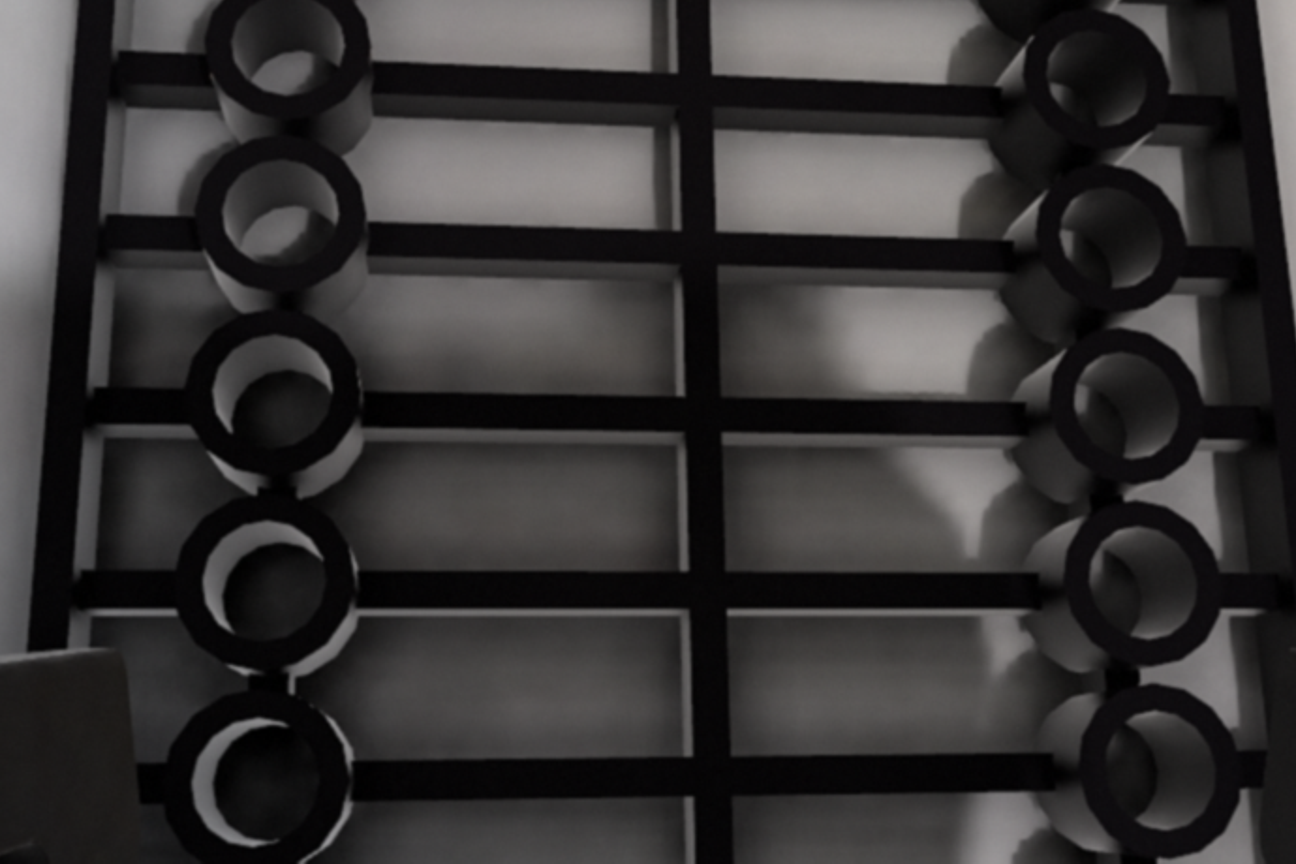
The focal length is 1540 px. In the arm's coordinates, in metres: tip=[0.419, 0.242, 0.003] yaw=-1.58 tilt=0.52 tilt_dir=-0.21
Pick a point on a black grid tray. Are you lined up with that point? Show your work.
Black grid tray: at (1251, 243)
Going straight down, the gripper lands at: (645, 756)
Offset right in the image ≈ 0.055 m
Offset up in the image ≈ 0.045 m
Image right, in the arm's axes = (cos(yaw), sin(yaw)) = (cos(-1.58), sin(-1.58)) = (-0.009, -1.000)
Image up, in the arm's axes = (-sin(yaw), cos(yaw)) = (1.000, -0.009)
Move = offset right × image right + offset up × image up = 0.055 × (-0.009, -1.000) + 0.045 × (1.000, -0.009) = (0.045, -0.055) m
Target = tip + move = (0.419, 0.242) + (0.045, -0.055) = (0.464, 0.187) m
Distance to move = √(0.045² + (-0.055)²) = 0.071 m
Lined up (within 0.02 m)? 0.071 ≥ 0.02, so no
